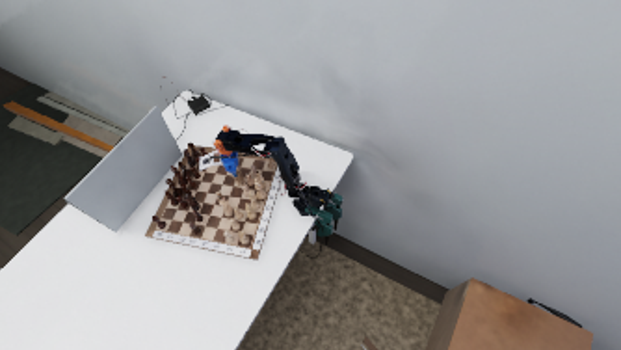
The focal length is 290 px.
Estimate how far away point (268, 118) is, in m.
1.102
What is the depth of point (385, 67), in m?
0.684
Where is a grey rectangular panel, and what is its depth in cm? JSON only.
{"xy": [112, 192], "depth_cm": 84.1}
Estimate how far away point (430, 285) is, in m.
1.436
